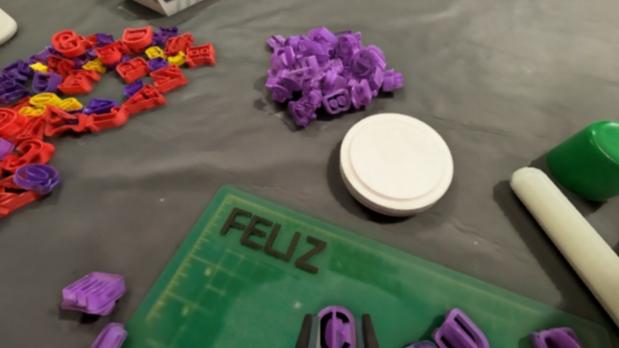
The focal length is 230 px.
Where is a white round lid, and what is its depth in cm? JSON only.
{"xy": [371, 170], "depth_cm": 19.3}
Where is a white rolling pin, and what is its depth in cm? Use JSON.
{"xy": [532, 185], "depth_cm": 18.2}
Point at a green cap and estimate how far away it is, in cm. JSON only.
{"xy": [605, 158], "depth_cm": 17.4}
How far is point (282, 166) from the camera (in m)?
0.216
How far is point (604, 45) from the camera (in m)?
0.322
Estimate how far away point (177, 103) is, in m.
0.256
